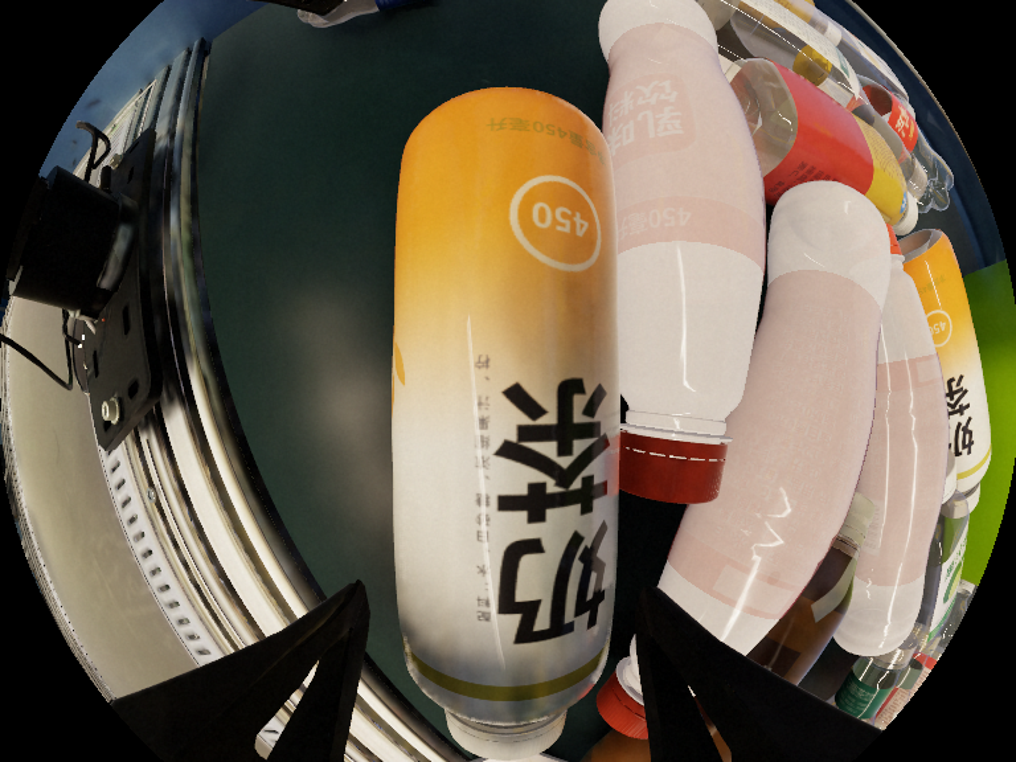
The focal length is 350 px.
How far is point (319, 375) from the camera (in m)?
0.116
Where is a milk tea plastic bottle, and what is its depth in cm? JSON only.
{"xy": [500, 447], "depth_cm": 5.8}
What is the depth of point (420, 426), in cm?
6.4
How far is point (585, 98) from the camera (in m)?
0.123
